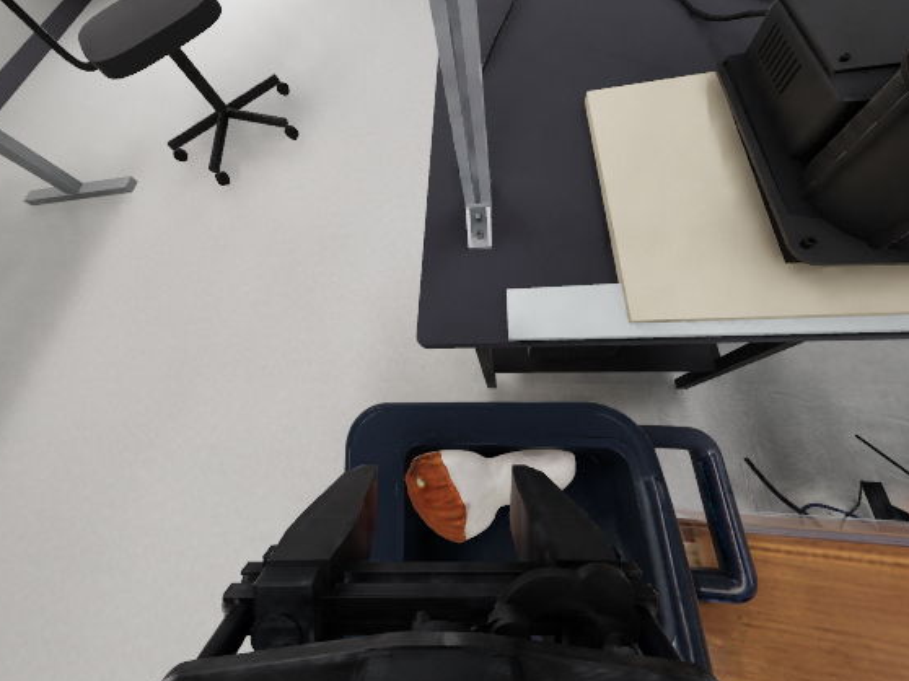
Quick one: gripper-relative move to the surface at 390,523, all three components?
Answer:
2.6 centimetres left, 3.4 centimetres down and 3.4 centimetres forward.
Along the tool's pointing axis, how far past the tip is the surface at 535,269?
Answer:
About 13.5 centimetres.
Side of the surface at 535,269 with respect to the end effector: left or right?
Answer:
Right.
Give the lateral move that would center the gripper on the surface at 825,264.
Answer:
21.9 centimetres right.
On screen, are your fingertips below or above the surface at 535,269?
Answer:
Below.
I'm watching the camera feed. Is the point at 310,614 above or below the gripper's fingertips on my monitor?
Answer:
Below.
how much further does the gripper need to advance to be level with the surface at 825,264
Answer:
About 6.8 centimetres.
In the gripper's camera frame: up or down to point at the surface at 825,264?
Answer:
Up.
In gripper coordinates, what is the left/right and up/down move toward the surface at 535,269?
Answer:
7.1 centimetres right and 10.1 centimetres up.
